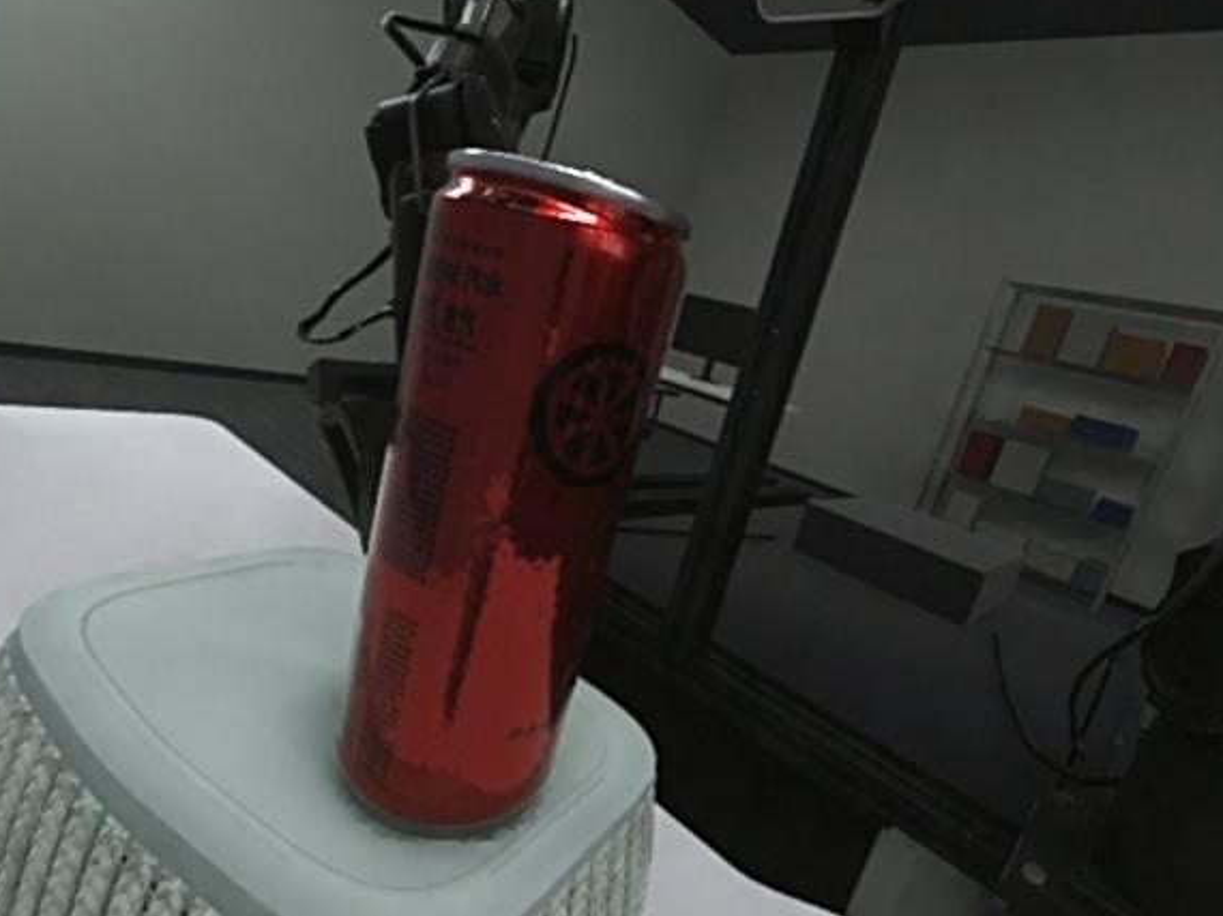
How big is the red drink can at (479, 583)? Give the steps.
Real span ≈ 14.5 cm
Edges: (421, 838), (575, 171)
Apparent span = √((575 - 421)² + (838 - 171)²) = 685 px
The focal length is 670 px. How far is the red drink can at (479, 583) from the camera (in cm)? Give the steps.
Distance = focal length × real span / apparent span = 670 × 14.5 / 685 = 14.2 cm
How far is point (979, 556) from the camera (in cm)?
83.8
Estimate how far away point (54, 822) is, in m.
0.155
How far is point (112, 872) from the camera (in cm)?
14.5
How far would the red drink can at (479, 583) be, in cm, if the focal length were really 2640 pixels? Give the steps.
Distance = focal length × real span / apparent span = 2640 × 14.5 / 685 = 55.9 cm
